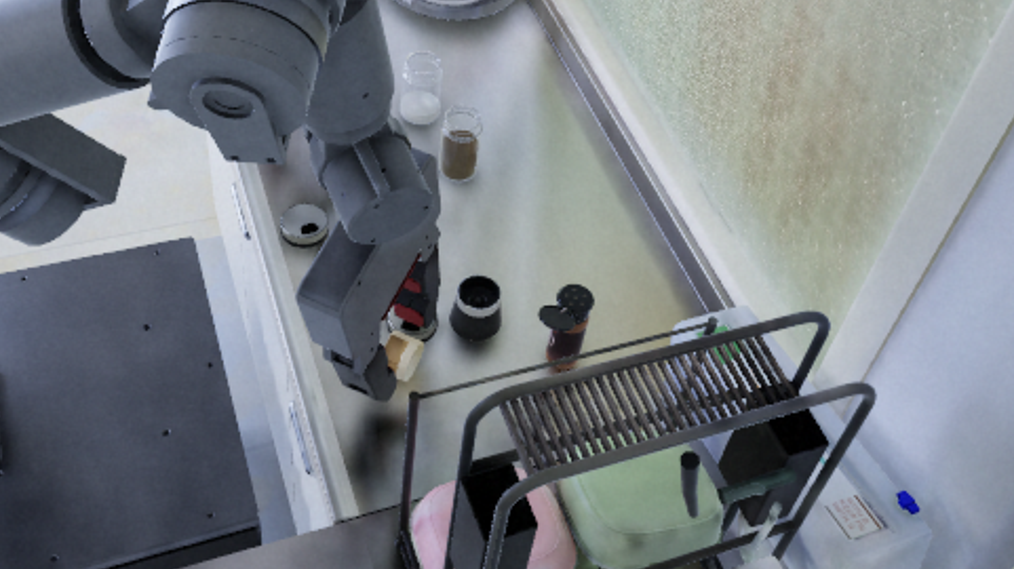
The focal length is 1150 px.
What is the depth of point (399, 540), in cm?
111.2
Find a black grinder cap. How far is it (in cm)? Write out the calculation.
Position in the image: (475, 306)
Opposite edges: (475, 274), (475, 341)
Size in pixels = 341 - 274 = 67 px
Actual size ≈ 7.6 cm
Depth = focal length × actual size / size in pixels = 1150 × 7.6 / 67 = 130.4 cm
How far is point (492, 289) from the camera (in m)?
1.321
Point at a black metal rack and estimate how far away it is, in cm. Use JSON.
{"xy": [555, 443], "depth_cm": 75.8}
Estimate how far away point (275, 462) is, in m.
2.053
